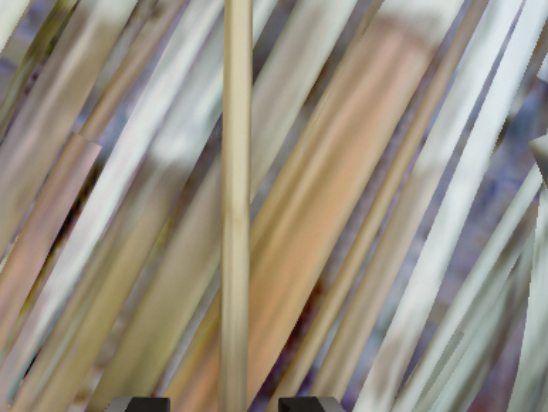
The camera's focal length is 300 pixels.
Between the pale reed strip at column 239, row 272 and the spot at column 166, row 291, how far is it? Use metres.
approx. 0.022m
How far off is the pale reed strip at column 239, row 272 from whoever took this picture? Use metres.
approx. 0.079m
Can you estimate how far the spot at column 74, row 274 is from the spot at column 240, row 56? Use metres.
approx. 0.080m
